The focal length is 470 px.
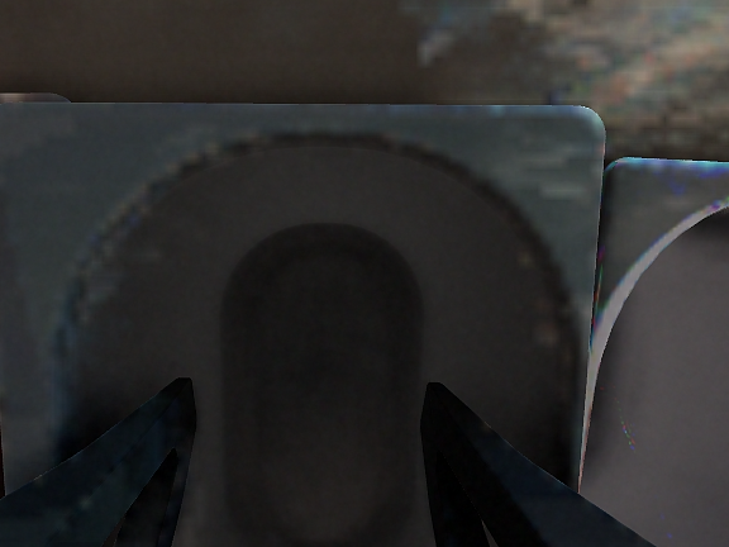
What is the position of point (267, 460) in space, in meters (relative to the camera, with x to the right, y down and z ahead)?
(-0.037, 0.071, 0.179)

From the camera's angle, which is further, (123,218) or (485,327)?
(485,327)

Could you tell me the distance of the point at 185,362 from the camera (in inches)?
5.11

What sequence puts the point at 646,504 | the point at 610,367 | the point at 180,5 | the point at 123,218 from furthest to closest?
the point at 610,367
the point at 646,504
the point at 180,5
the point at 123,218

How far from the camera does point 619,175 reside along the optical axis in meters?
0.10

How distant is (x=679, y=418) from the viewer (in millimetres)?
188

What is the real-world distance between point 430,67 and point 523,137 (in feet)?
0.13

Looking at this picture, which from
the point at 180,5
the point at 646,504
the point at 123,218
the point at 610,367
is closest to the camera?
the point at 123,218

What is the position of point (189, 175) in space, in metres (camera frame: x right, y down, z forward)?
(-0.029, -0.016, 0.076)

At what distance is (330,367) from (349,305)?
2.5 centimetres

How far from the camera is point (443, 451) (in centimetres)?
9.3

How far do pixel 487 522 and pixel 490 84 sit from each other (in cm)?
8.9

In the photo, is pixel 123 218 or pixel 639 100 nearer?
pixel 123 218

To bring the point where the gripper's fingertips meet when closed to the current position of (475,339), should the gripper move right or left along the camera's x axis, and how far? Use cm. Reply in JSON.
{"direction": "right", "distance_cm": 4.0}

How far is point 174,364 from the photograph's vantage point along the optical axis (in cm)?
12.2

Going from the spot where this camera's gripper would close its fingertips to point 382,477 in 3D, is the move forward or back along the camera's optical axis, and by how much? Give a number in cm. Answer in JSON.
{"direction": "forward", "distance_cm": 7.4}

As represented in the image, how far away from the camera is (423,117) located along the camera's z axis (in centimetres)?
7.7

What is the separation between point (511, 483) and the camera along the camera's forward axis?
0.07 m

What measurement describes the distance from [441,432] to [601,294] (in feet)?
0.15

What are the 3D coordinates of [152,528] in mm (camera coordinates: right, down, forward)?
(-39, 47, 85)

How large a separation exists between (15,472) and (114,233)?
43mm

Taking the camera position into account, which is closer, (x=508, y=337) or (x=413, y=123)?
(x=413, y=123)

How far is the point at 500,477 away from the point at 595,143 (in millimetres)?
55

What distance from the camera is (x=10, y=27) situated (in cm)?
9.7

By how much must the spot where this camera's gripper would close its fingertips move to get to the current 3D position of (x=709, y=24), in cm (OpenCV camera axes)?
(9.1, -8.6, 0.3)

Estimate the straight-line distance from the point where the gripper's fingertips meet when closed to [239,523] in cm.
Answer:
9.7

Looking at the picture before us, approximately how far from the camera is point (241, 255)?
158 mm
